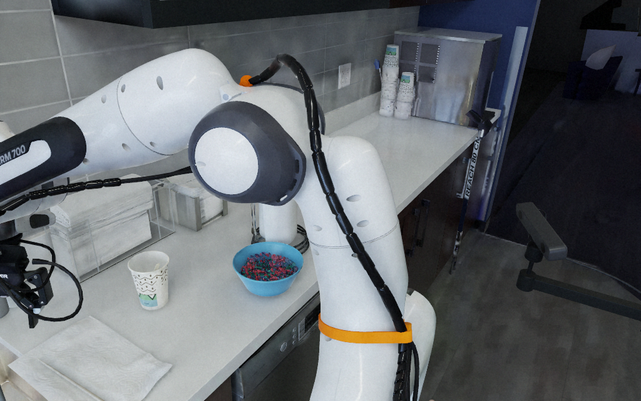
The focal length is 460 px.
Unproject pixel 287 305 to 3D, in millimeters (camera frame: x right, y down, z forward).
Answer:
(-79, 251, 1090)

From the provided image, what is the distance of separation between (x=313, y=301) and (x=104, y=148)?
756mm

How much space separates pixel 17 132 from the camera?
103.7 centimetres

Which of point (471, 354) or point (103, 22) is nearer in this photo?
point (103, 22)

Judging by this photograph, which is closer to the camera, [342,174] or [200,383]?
[342,174]

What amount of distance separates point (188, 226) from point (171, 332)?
1.467 feet

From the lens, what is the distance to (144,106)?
1.656 feet

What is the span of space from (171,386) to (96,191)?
556 mm

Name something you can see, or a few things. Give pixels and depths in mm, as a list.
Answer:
- napkin holder (186, 217): 1374 mm
- paper towel (104, 363): 903 mm
- white patterned paper cup (144, 270): 1074 mm

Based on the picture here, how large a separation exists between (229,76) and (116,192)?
780 millimetres

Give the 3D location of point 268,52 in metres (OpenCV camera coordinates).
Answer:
(-0.196, -0.553, 1.710)

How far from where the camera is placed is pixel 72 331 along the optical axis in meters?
0.974

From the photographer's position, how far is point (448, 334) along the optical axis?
226.0cm

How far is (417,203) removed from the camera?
181.2 centimetres

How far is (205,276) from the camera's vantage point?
3.873ft

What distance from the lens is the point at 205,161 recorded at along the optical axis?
444 millimetres

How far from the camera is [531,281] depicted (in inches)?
36.26

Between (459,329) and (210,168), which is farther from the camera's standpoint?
(459,329)
